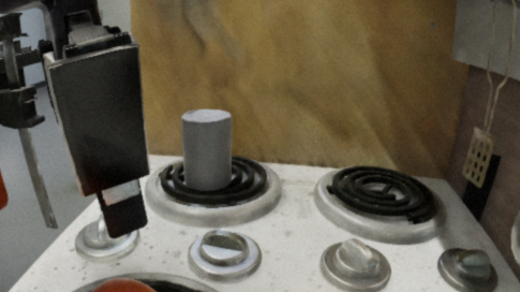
Operator: check: width of the dark grey cylinder seen at (209,166) < 100 mm?
Robot: yep
Operator: Actual length of the dark grey cylinder seen at (209,166), please. Measure in mm.
Robot: around 71 mm
Operator: Looking at this photo, is the dark grey cylinder seen at (209,166) or the spatula seen at (492,140) farther from where the picture was taken?
Robot: the dark grey cylinder
